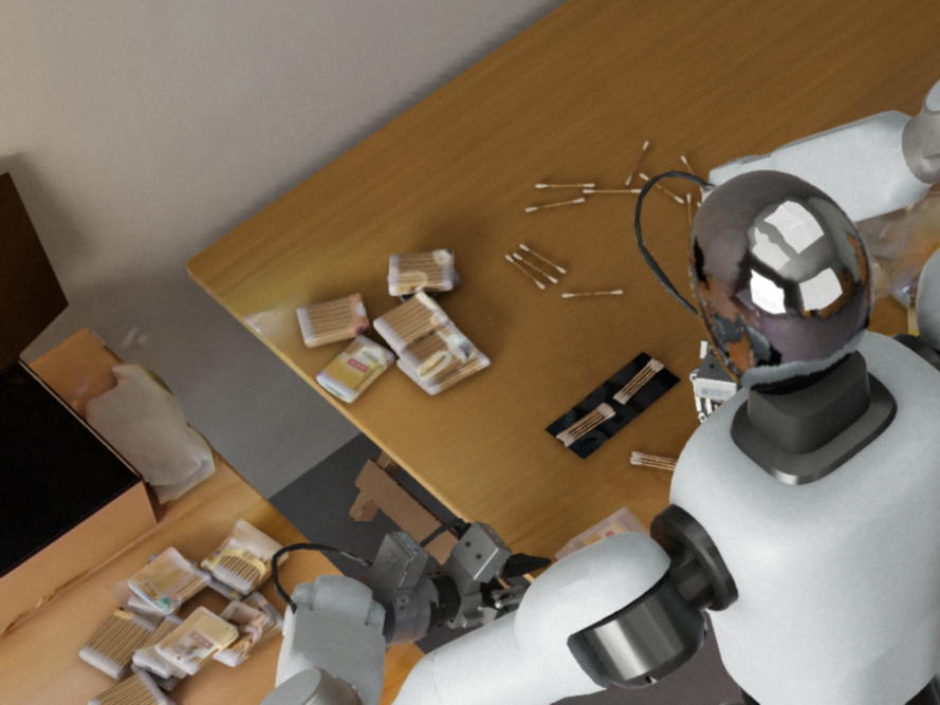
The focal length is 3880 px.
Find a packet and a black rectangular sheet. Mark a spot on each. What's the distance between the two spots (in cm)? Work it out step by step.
Packet: at (339, 383), depth ≈ 428.9 cm
Black rectangular sheet: at (657, 386), depth ≈ 425.3 cm
Gap in the image plane ≈ 35.0 cm
Depth gap = 428.9 - 425.3 = 3.6 cm
Distance = √(gap in the image plane² + depth gap²) = √(35.0² + 3.6²) = 35.2 cm
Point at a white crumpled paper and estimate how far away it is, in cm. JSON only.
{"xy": [145, 413], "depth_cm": 430.6}
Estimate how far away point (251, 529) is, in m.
4.154
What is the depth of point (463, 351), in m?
4.279
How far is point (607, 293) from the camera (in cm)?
434.5
